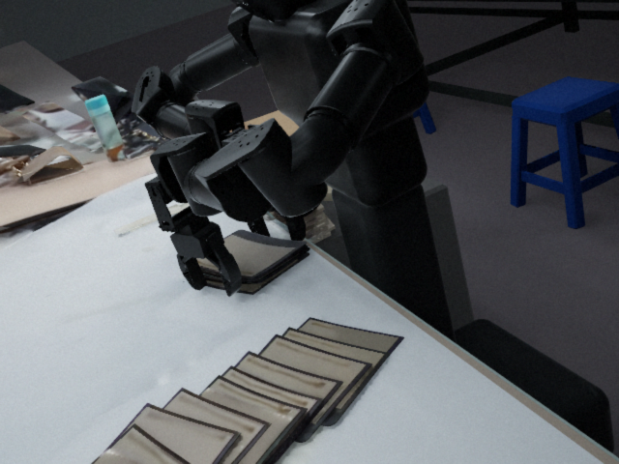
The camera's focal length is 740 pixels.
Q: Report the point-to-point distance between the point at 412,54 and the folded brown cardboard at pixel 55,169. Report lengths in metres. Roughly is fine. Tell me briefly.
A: roughly 1.7 metres
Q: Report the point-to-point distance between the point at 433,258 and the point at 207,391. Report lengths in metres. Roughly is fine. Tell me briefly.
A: roughly 0.6 metres
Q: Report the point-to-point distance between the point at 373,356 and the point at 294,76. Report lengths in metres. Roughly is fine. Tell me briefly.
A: roughly 0.5 metres
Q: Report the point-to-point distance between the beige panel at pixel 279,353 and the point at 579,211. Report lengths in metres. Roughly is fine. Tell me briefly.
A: roughly 2.0 metres
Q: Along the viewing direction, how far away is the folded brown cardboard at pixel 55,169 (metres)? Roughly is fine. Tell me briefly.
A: Maybe 2.4 metres.
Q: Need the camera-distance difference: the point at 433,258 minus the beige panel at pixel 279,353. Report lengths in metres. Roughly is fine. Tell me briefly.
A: About 0.4 metres further away.
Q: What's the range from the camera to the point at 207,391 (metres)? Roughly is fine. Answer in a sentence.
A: It's roughly 1.1 metres from the lens.
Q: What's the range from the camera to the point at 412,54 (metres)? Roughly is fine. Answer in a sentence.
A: That's 1.1 metres.
